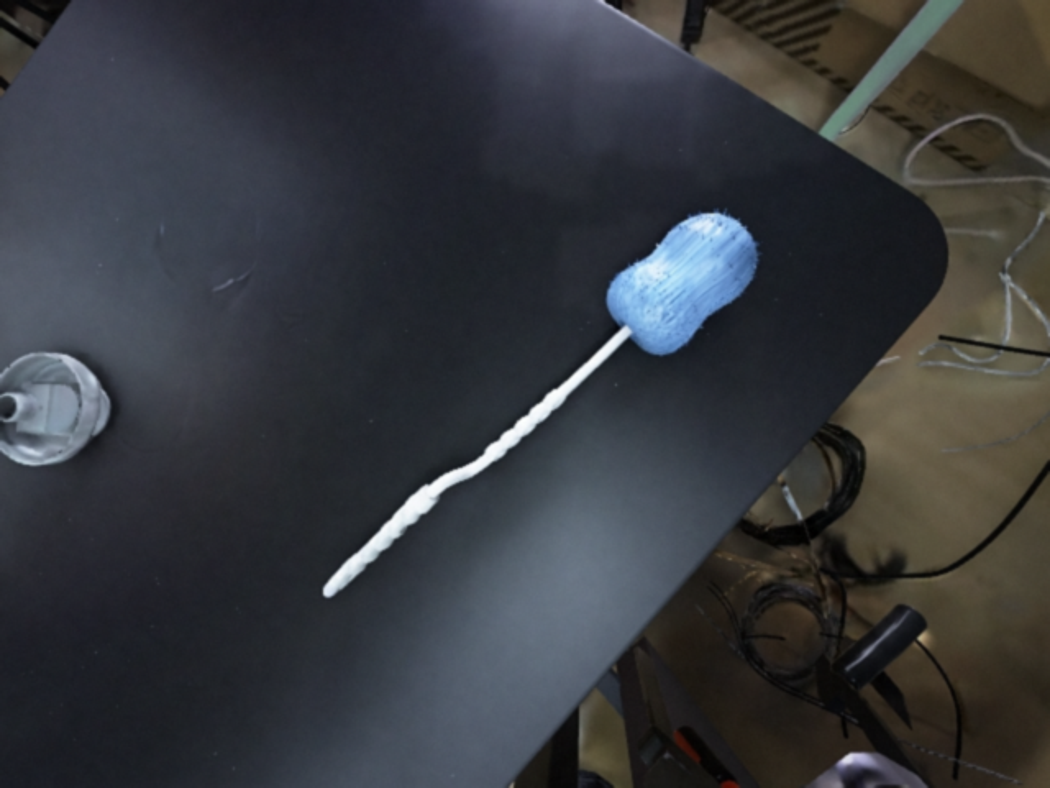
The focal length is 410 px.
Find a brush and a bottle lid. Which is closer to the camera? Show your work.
Brush: pixel (653, 299), depth ≈ 22.0 cm
Bottle lid: pixel (48, 391), depth ≈ 32.3 cm
Compare the depths: 22.0 < 32.3
Closer to the camera: brush
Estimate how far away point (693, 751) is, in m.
0.33
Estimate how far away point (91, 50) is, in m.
0.35
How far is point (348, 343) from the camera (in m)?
0.30
